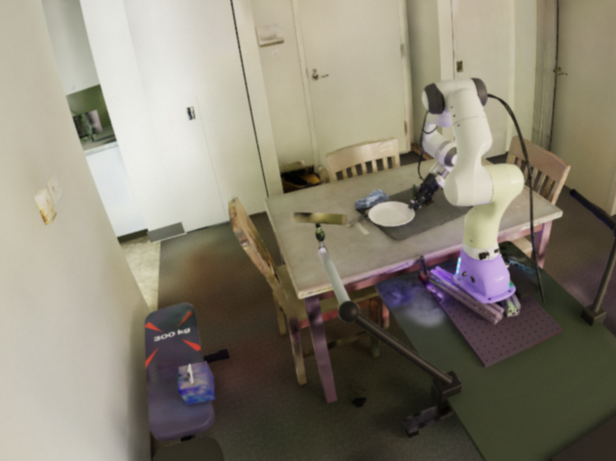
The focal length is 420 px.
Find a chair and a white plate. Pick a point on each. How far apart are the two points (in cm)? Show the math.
Chair: pixel (277, 276), depth ≈ 209.9 cm
White plate: pixel (389, 213), depth ≈ 180.3 cm
Gap across the image ≈ 60.5 cm
Depth gap = 209.9 - 180.3 = 29.6 cm
Straight-line distance = √(gap across the image² + depth gap²) = √(60.5² + 29.6²) = 67.4 cm
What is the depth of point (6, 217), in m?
0.993
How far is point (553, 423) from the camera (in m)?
0.909
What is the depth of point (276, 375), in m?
2.066
